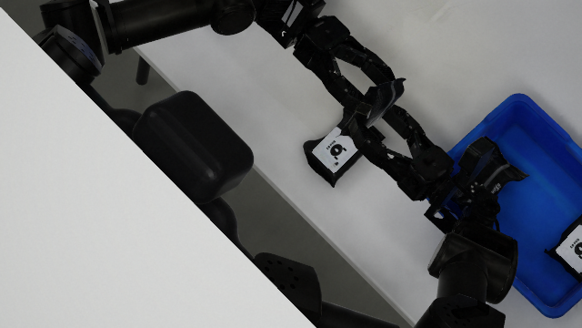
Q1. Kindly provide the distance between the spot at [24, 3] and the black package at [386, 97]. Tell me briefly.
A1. Approximately 1.31m.

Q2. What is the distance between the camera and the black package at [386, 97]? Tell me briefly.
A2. 3.59m, roughly.

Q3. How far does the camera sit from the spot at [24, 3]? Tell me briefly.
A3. It's 4.68m away.

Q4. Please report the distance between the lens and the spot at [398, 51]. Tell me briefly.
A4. Somewhere near 3.85m.

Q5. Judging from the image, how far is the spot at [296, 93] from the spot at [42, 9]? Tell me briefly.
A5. About 0.52m.

